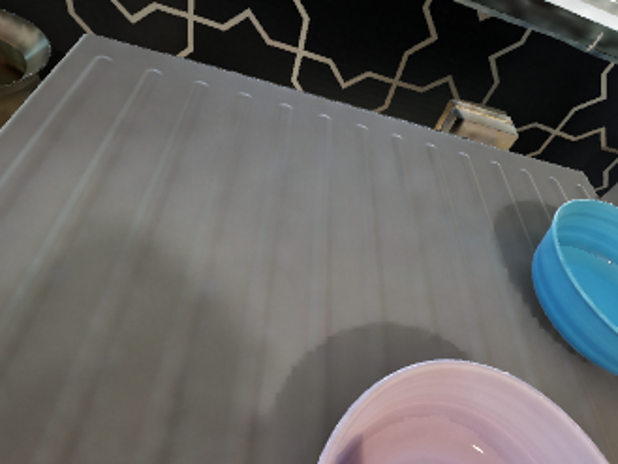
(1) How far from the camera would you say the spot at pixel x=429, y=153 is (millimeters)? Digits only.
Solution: 295
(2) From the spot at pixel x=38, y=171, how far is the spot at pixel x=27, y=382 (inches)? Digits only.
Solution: 4.1
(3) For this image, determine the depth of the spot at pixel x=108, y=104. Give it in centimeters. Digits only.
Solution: 24.6
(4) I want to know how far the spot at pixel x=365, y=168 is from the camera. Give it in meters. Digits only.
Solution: 0.263
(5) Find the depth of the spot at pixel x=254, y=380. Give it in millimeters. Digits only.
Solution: 159
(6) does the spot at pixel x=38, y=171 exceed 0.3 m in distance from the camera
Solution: No.
